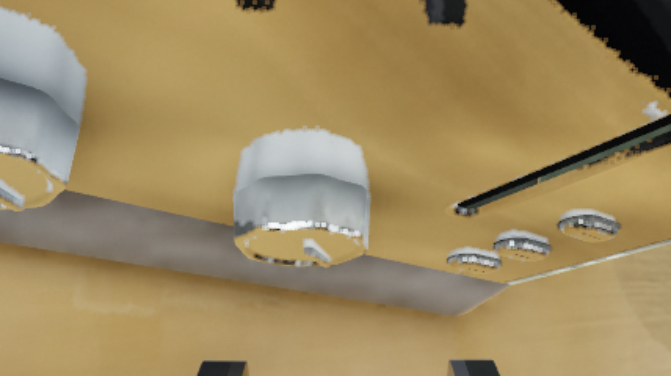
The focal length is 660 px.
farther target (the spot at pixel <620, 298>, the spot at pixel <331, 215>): the spot at pixel <620, 298>
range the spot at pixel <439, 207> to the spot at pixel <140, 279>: 7.6 cm
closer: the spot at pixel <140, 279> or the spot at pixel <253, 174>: the spot at pixel <253, 174>
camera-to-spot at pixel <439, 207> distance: 13.7 cm
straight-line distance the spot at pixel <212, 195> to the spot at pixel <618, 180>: 7.9 cm
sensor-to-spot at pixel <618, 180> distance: 12.6 cm
